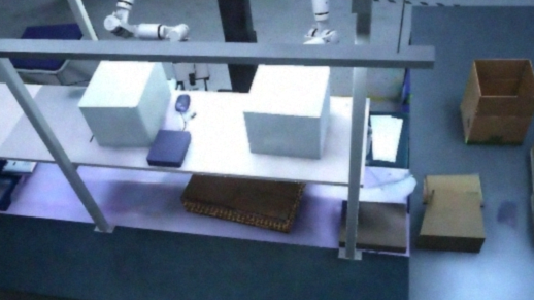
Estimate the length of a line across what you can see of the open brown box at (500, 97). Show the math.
True size ≈ 37.0 cm
Edges: (499, 145), (501, 58)
Size in pixels = √((501 − 499)² + (145 − 58)²) = 87 px
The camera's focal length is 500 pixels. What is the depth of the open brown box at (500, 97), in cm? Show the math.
Distance from the camera = focal length × true size / size in pixels = 500 × 37.0 / 87 = 212.6 cm
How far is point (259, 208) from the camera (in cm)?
198.1
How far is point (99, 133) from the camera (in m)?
1.823
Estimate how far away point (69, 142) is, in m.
1.916
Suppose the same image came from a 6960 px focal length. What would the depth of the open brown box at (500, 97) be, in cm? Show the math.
Distance from the camera = focal length × true size / size in pixels = 6960 × 37.0 / 87 = 2960.0 cm
